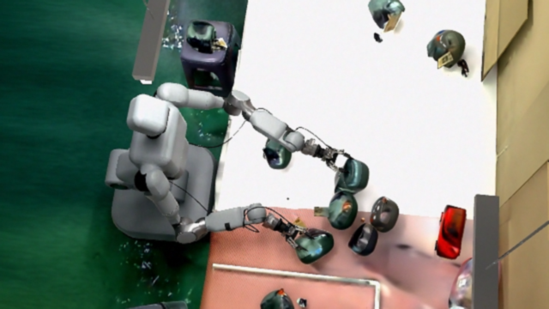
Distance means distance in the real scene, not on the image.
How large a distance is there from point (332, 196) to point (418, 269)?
0.54 metres

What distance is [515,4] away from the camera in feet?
9.67

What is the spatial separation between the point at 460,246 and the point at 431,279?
0.21 metres

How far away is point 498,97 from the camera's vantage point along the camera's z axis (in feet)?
10.76

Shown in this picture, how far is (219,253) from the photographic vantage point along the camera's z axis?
316.7 centimetres

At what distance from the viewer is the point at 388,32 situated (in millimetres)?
3413

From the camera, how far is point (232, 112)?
123.05 inches

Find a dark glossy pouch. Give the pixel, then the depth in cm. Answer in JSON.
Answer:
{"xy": [201, 33], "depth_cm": 375.2}

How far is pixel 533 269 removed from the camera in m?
2.44

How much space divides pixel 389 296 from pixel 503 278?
524mm

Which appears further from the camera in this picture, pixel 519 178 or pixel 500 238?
pixel 500 238

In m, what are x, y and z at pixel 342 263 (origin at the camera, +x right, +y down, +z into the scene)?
(0.332, 0.528, 3.094)

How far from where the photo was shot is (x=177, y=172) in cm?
298.2

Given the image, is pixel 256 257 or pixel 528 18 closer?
pixel 528 18

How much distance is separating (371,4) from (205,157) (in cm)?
130.0

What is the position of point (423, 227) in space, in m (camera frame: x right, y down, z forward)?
(0.730, 0.355, 3.115)

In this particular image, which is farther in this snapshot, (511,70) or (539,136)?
(511,70)

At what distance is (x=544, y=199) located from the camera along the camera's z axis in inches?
94.37
